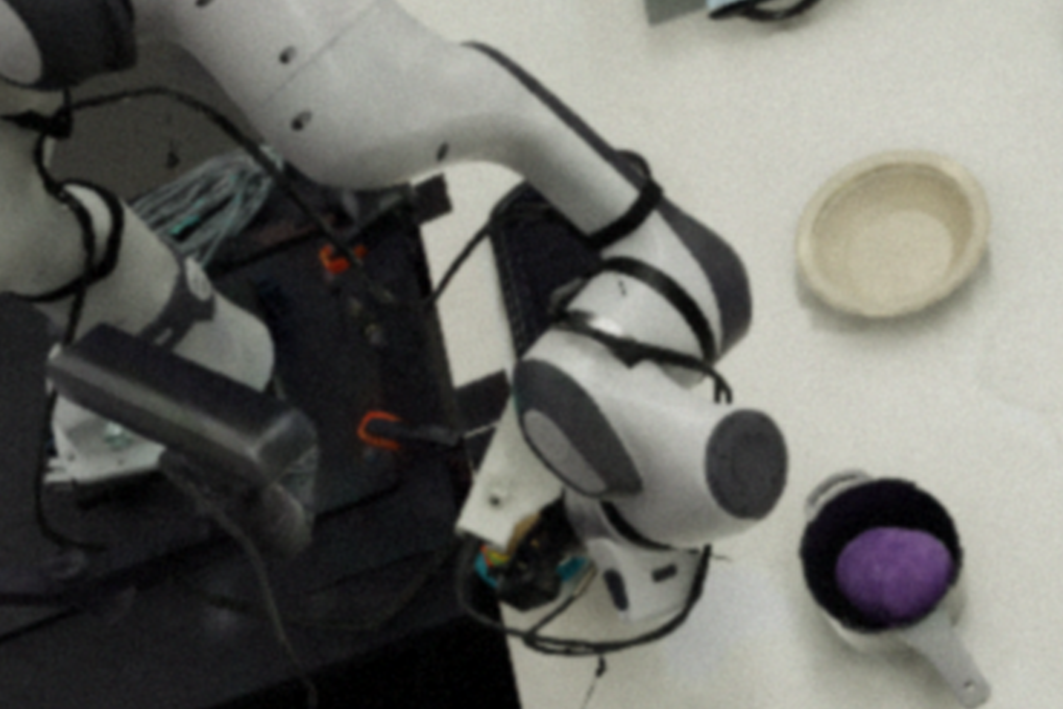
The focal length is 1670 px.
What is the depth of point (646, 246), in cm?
106.0
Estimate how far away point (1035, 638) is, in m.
1.210
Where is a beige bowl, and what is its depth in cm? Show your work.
Position in the image: (903, 214)
Edges: (795, 233), (987, 233)
Apparent size = 987 - 795 = 192 px
Actual size ≈ 15.6 cm
Distance from the camera = focal length * actual size / apparent size = 1670 * 15.6 / 192 = 135.7 cm
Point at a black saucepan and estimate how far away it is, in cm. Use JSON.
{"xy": [949, 658], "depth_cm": 114.7}
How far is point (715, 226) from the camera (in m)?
1.443
